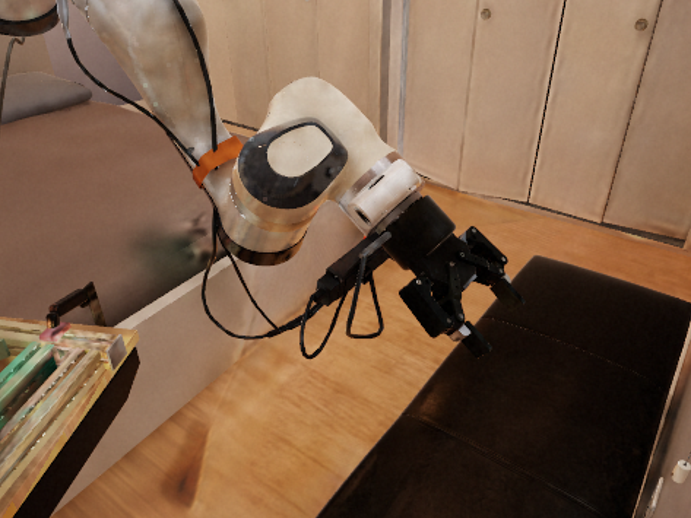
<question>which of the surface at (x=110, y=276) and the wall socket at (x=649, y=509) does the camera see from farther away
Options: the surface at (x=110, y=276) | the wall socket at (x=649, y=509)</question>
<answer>the surface at (x=110, y=276)</answer>
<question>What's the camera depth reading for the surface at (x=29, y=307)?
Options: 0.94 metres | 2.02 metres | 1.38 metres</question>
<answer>1.38 metres</answer>
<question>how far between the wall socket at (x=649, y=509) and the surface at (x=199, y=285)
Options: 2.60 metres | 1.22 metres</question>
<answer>1.22 metres</answer>
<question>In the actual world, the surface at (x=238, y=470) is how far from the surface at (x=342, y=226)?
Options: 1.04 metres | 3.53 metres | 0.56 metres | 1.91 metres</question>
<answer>1.04 metres</answer>
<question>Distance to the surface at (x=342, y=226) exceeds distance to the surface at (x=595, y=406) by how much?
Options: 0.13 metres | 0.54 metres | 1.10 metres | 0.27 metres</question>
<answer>1.10 metres</answer>
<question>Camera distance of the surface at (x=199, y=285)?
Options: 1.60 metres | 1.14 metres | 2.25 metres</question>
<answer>1.60 metres</answer>
